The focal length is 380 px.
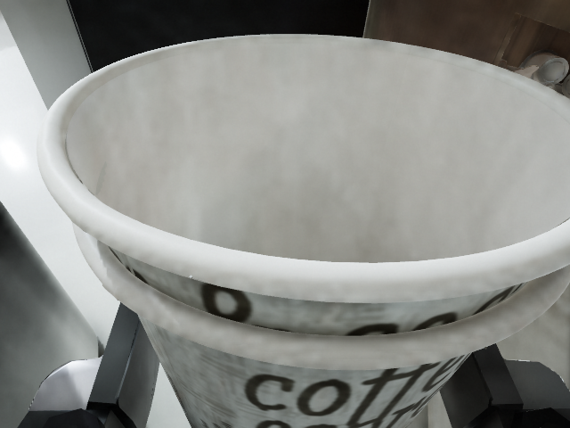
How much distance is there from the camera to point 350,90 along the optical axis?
101mm

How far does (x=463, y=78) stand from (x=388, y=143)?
0.024 meters

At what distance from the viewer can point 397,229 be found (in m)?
0.110

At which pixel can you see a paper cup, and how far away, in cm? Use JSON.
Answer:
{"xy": [373, 194], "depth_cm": 11.2}

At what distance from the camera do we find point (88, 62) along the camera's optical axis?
16.8 cm

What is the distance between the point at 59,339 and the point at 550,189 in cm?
18.8

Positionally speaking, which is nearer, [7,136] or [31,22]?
[31,22]

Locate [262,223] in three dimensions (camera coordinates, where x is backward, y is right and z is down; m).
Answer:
(-0.124, -0.008, 0.003)

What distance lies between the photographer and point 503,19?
10.30 inches

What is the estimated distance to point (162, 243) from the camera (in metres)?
0.033

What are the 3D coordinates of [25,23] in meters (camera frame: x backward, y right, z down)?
(-0.242, -0.173, -0.127)

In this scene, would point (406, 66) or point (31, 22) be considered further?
point (31, 22)

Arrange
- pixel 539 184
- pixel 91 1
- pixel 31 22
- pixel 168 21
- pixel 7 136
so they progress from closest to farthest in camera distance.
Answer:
pixel 539 184
pixel 91 1
pixel 168 21
pixel 31 22
pixel 7 136

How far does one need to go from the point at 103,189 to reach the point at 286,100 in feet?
0.187

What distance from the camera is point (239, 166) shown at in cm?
11.0

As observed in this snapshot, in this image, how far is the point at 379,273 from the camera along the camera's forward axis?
31 mm

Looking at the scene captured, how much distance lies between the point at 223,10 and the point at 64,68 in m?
0.099

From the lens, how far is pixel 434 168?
95mm
